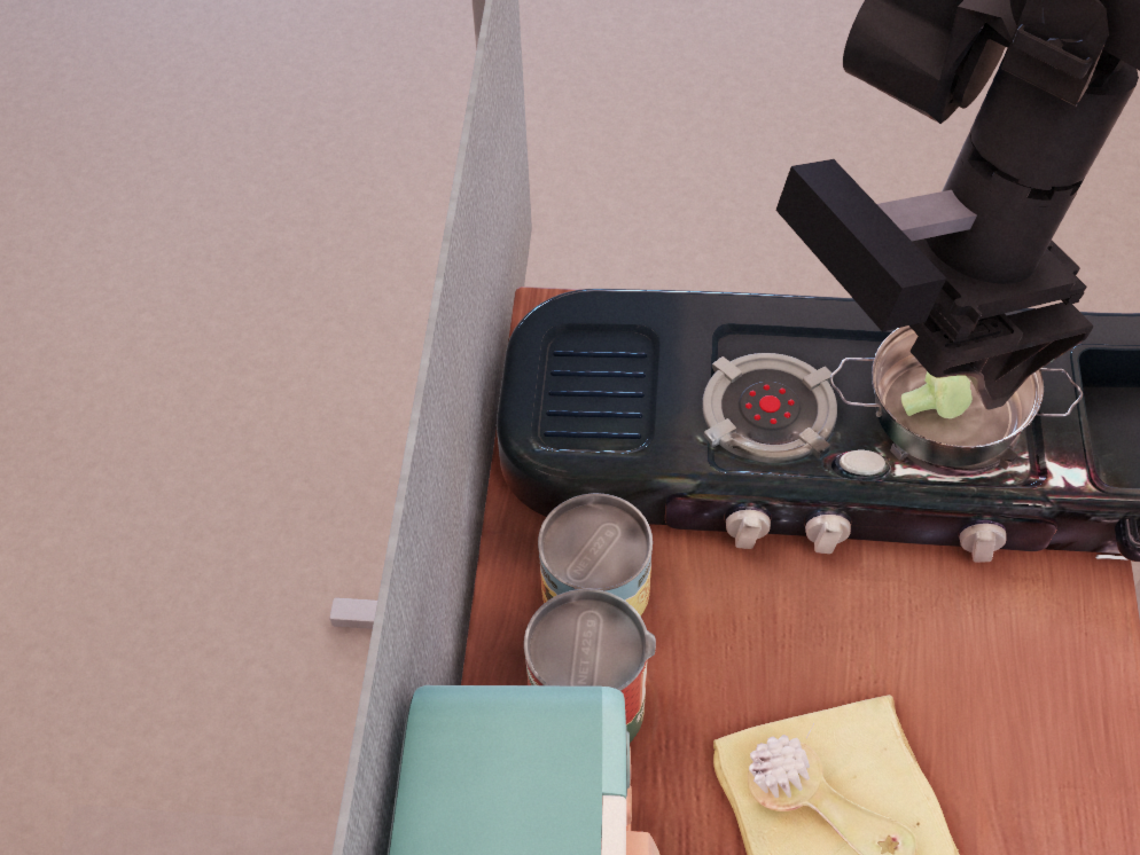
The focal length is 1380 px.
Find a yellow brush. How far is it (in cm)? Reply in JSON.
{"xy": [785, 774], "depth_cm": 72.9}
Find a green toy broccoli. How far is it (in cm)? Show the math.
Location: (930, 395)
Edges: (907, 392), (971, 397)
Span in pixels = √((971 - 907)² + (397 - 392)²) = 64 px
Actual span ≈ 3.7 cm
Distance = focal length × actual span / span in pixels = 1380 × 3.7 / 64 = 79.8 cm
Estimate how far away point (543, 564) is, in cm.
78.6
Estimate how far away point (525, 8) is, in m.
2.25
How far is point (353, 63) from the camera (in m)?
2.20
